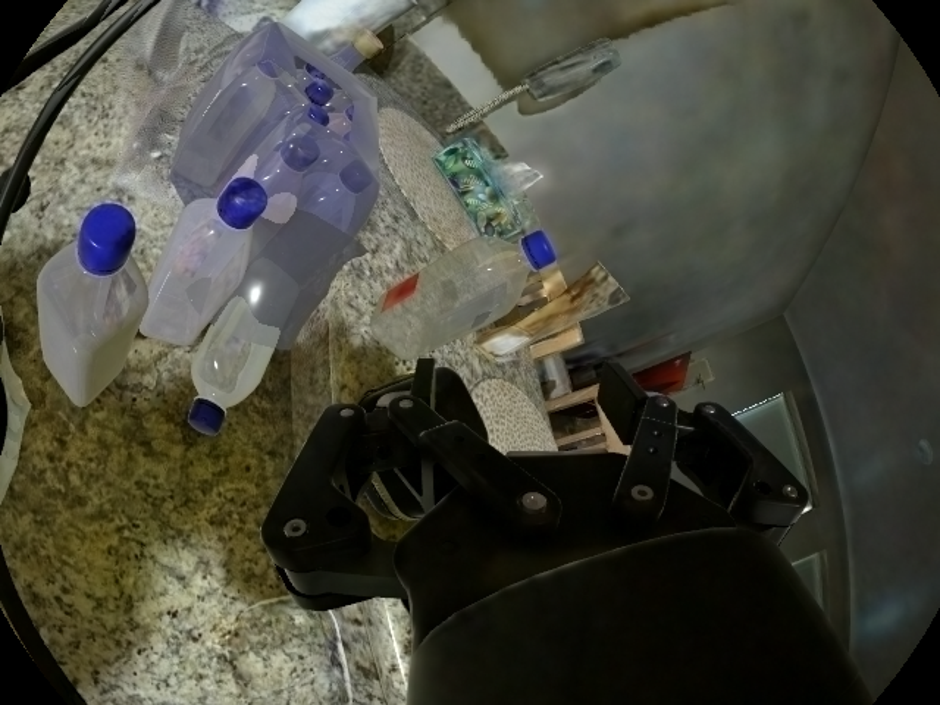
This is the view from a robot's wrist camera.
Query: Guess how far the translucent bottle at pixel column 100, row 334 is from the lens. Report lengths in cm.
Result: approx. 12.1 centimetres
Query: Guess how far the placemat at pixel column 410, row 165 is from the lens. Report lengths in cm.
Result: approx. 56.9 centimetres
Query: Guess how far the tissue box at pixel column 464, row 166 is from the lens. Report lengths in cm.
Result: approx. 67.5 centimetres
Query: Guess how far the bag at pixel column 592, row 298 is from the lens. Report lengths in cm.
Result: approx. 52.9 centimetres
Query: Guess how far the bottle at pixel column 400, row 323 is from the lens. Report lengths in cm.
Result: approx. 32.6 centimetres
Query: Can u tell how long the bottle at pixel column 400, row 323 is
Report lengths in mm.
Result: approx. 154 millimetres
